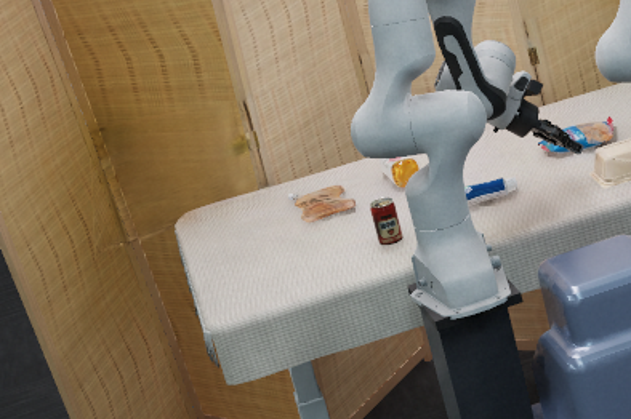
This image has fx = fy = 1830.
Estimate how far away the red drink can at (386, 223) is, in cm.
377.4
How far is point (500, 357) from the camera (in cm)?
351.4
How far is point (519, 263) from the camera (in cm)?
375.0
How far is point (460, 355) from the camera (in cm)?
348.7
